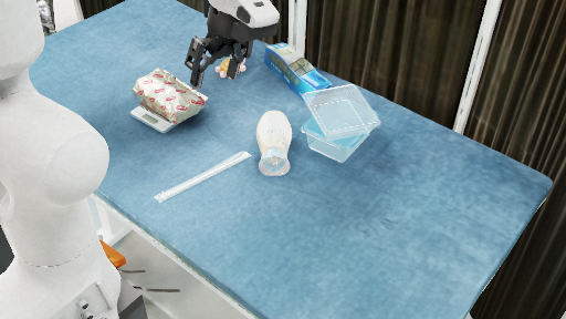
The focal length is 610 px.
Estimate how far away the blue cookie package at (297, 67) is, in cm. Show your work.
True size ≈ 6.9 cm
Endpoints: (284, 81), (305, 59)
Apparent size = √((305 - 284)² + (81 - 59)²) = 30 px
Distance = focal length × true size / apparent size = 610 × 6.9 / 30 = 140.3 cm
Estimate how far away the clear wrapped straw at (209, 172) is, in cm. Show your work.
True size ≈ 20.6 cm
Endpoints: (156, 199), (248, 153)
Apparent size = √((248 - 156)² + (199 - 153)²) = 103 px
Distance = focal length × true size / apparent size = 610 × 20.6 / 103 = 122.0 cm
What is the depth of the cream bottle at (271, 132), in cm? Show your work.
True size ≈ 7.1 cm
Endpoints: (256, 132), (291, 132)
Apparent size = 291 - 256 = 35 px
Distance = focal length × true size / apparent size = 610 × 7.1 / 35 = 123.7 cm
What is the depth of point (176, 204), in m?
1.14
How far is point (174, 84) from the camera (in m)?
1.31
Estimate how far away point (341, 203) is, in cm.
114.4
